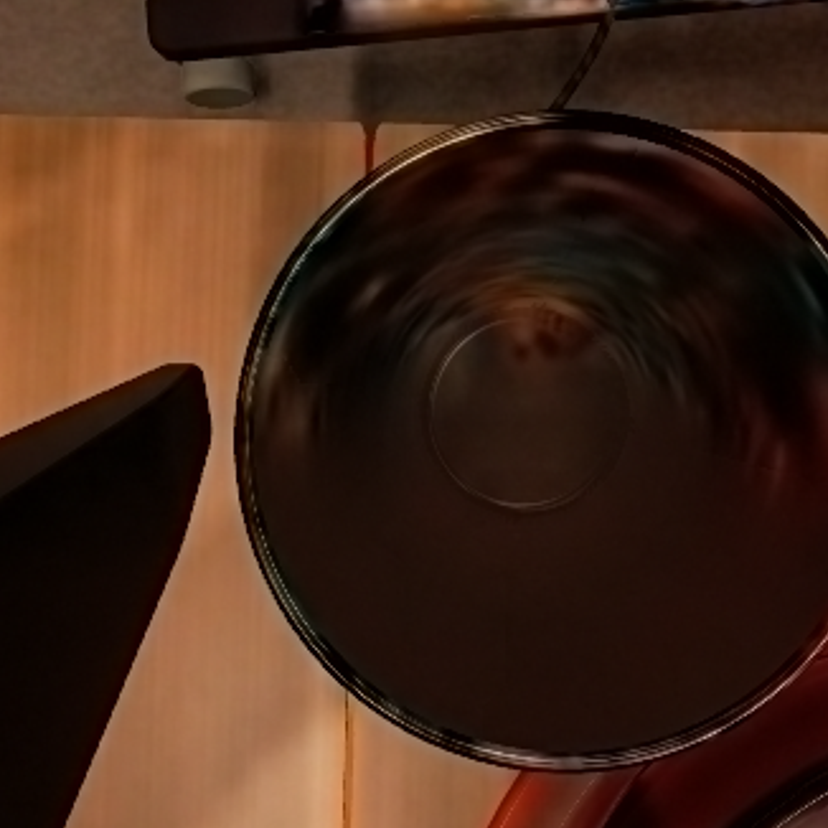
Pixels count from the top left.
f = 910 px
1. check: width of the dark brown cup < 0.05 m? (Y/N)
N.
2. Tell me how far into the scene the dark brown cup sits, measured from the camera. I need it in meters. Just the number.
0.195
